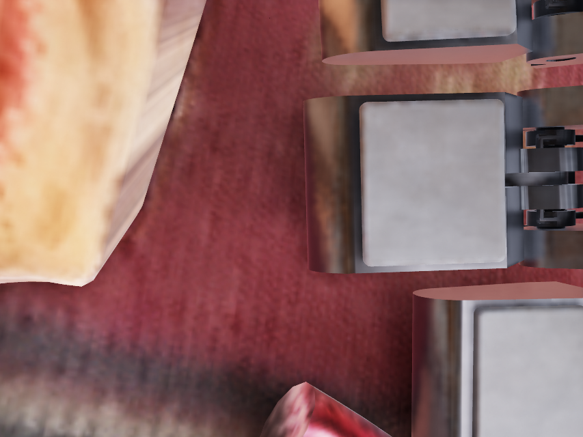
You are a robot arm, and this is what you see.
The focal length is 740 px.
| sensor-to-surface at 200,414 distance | 0.127 meters |
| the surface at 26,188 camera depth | 0.092 meters |
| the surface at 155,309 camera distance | 0.127 meters |
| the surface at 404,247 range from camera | 0.117 meters |
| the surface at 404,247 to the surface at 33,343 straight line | 0.060 meters |
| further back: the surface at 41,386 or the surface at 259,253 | The surface at 259,253 |
